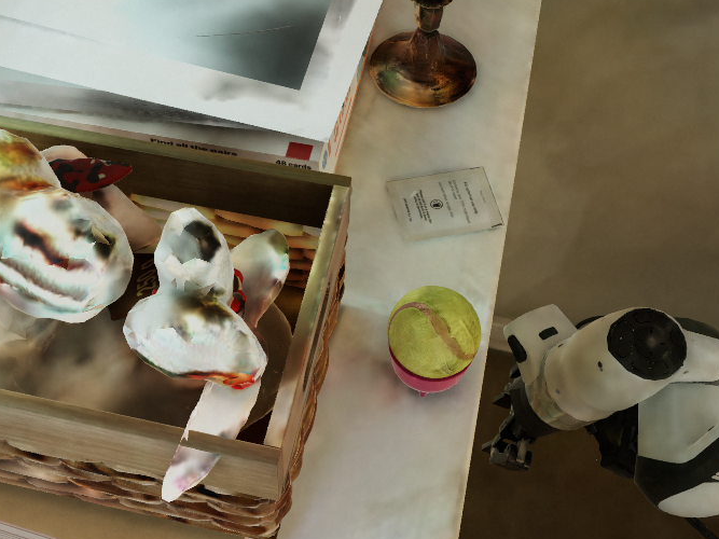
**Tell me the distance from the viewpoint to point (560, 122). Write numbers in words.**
one hundred fifty-seven centimetres

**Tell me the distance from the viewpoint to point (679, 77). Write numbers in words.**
one hundred forty-six centimetres

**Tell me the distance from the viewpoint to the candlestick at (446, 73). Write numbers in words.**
ninety-four centimetres

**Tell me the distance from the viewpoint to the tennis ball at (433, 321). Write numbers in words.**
seventy-one centimetres

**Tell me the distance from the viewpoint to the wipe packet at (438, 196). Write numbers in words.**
eighty-seven centimetres

